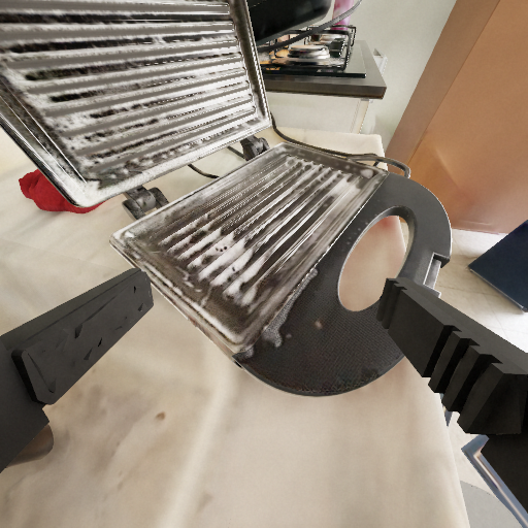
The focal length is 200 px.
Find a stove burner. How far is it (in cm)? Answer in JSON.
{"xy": [305, 54], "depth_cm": 35.1}
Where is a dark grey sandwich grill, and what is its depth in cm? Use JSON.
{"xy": [293, 231], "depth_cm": 14.8}
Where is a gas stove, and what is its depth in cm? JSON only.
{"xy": [358, 63], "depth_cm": 38.6}
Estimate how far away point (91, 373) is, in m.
0.210
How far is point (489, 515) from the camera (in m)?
0.423
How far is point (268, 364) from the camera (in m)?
0.087
